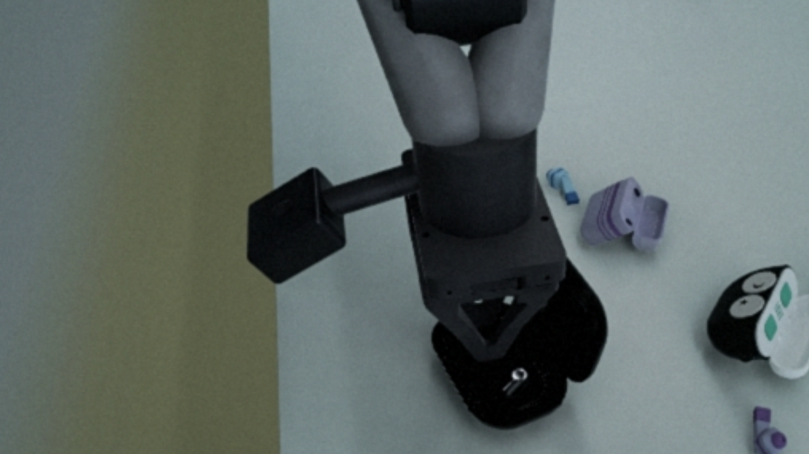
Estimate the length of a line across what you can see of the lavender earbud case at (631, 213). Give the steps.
Actual span ≈ 5.7 cm
Opposite edges: (586, 209), (666, 216)
Apparent span = √((666 - 586)² + (216 - 209)²) = 80 px
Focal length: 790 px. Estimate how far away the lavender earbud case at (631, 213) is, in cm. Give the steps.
Depth = focal length × actual span / apparent span = 790 × 5.7 / 80 = 56.3 cm
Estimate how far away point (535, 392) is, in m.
0.44
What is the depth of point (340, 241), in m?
0.36
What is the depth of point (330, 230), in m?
0.35
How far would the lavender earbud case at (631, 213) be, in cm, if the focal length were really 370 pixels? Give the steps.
Depth = focal length × actual span / apparent span = 370 × 5.7 / 80 = 26.4 cm
